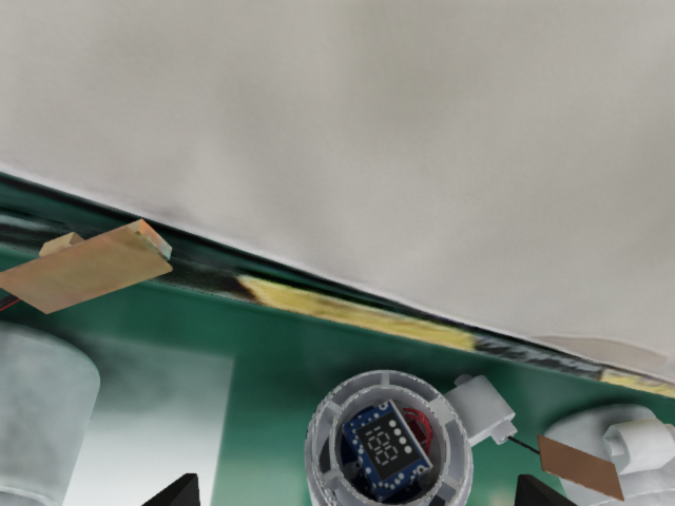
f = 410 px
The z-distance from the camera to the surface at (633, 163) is 9 cm.
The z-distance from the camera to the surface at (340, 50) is 7 cm.
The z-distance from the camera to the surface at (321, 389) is 17 cm.
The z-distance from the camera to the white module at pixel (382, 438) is 14 cm.
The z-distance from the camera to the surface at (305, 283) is 11 cm.
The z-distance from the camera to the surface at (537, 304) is 13 cm.
